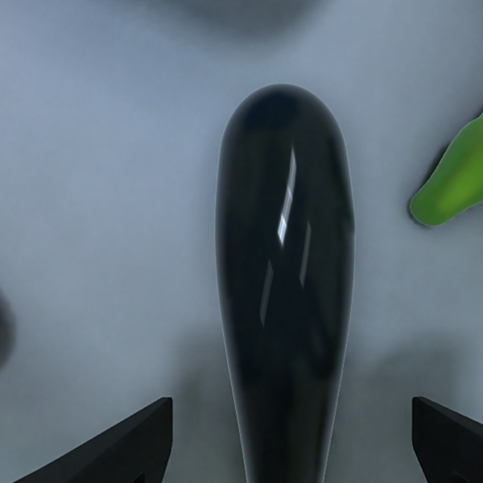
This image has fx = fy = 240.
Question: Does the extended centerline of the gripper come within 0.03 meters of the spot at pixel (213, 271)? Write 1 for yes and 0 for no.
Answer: 0

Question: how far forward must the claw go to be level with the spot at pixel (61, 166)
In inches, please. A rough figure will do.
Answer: The forward distance from the fingertips along the gripper's pointing direction to the spot at pixel (61, 166) is 2 inches.

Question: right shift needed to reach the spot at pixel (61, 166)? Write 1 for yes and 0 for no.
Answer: 0

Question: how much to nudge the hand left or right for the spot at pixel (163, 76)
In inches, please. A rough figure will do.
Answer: Laterally, the spot at pixel (163, 76) lies away from the gripper tips by 2 inches left.

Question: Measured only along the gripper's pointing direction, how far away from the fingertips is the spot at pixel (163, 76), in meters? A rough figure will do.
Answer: The gripper's remaining advance to be level with the spot at pixel (163, 76) is 0.04 meters.

